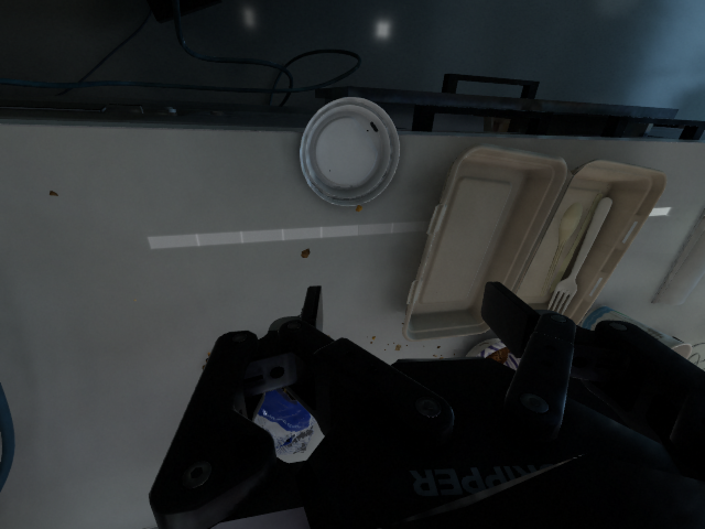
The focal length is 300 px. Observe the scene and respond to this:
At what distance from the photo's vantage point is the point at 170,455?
64mm

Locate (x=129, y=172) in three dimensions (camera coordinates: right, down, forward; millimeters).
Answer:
(-182, -75, 245)

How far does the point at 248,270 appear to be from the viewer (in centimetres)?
31.5

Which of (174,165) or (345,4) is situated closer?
(174,165)

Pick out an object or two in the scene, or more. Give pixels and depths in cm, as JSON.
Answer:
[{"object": "beige takeaway container", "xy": [506, 192], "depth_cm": 33.6}, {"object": "white round lid", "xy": [350, 162], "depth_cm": 28.7}, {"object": "cream plastic spoon", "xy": [570, 227], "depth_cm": 40.0}, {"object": "cream plastic fork", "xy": [600, 216], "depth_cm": 39.5}, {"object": "folded paper towel", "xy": [679, 273], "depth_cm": 53.9}]

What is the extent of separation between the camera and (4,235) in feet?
0.795

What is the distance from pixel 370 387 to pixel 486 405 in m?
0.031

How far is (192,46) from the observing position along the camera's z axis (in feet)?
2.844

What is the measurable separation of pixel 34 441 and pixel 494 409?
50.9 centimetres

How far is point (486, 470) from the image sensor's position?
6.3 cm

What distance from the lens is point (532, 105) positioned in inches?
21.76

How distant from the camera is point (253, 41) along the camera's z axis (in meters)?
0.899

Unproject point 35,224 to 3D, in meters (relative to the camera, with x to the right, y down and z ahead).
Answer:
(-0.258, -0.033, 0.244)

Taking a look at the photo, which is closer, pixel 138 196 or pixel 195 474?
pixel 195 474

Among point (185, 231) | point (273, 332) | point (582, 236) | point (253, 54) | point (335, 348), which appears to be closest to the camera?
point (335, 348)

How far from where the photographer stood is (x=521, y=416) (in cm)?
6.8

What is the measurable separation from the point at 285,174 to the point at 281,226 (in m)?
0.052

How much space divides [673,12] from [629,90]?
28.4 centimetres
